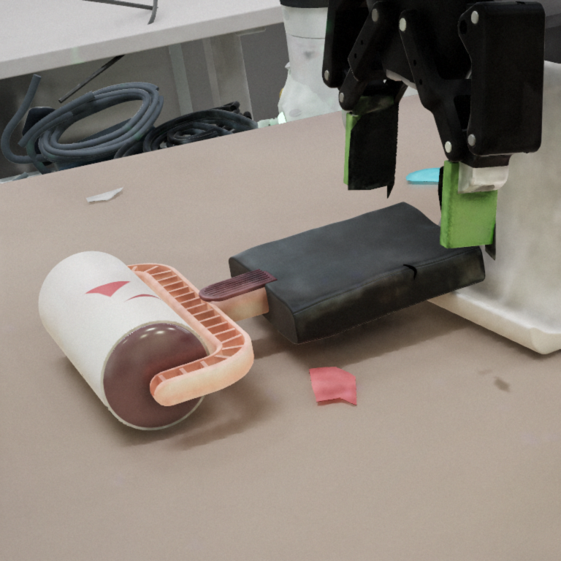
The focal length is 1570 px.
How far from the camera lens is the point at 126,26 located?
157.8cm

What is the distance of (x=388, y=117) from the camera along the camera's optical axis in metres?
0.722

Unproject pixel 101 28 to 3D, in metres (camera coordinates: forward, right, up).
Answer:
(1.588, -0.181, 0.254)

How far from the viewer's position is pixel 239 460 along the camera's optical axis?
1.929 ft

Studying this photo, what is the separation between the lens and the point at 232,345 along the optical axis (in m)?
0.626

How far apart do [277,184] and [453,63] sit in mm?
260

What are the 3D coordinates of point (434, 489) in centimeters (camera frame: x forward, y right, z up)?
(54.5, 5.4, -7.2)

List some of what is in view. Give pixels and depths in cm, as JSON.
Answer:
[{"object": "light blue paper scrap", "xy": [422, 174], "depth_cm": 86.4}, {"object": "red paper scrap", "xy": [331, 385], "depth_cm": 63.2}]

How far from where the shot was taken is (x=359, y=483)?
55.7 cm

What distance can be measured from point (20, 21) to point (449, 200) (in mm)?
1136

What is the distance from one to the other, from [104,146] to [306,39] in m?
0.352

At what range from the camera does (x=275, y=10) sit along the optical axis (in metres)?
1.560

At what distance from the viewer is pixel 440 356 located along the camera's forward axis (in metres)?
0.646

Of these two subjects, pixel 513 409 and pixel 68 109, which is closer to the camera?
pixel 513 409

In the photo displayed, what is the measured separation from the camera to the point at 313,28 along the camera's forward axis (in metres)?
1.141

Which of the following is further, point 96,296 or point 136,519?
point 96,296

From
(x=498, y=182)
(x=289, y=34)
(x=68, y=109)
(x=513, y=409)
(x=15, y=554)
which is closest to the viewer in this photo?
(x=15, y=554)

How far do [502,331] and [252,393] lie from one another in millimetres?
105
